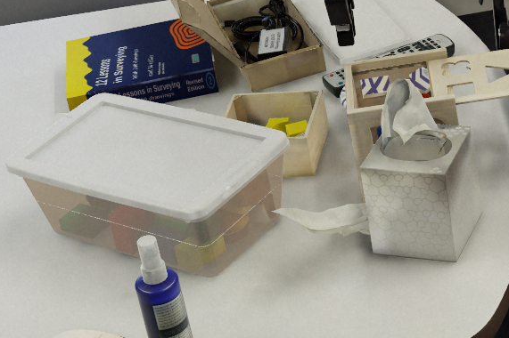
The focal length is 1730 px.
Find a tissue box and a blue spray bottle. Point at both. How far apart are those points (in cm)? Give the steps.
Tissue box: at (422, 201), depth ~ 209.4 cm
Blue spray bottle: at (164, 298), depth ~ 193.1 cm
Offset across the image ~ 31.2 cm
Depth offset = 209.4 - 193.1 = 16.3 cm
Total distance = sqrt(offset across the image**2 + depth offset**2) = sqrt(31.2**2 + 16.3**2) = 35.2 cm
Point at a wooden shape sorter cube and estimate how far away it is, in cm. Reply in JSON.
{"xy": [443, 98], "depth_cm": 220.0}
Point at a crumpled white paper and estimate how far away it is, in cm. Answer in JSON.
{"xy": [349, 218], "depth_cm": 215.6}
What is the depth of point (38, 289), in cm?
221.5
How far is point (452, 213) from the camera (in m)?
2.10
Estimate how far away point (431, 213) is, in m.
2.10
